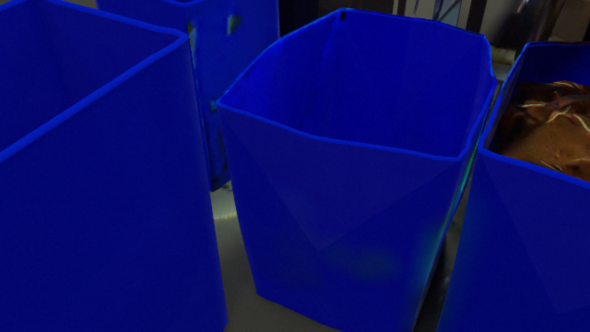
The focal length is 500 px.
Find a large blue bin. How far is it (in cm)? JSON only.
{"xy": [355, 223], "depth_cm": 121.3}
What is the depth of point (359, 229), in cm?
122.2
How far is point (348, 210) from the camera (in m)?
1.189
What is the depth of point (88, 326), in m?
0.978
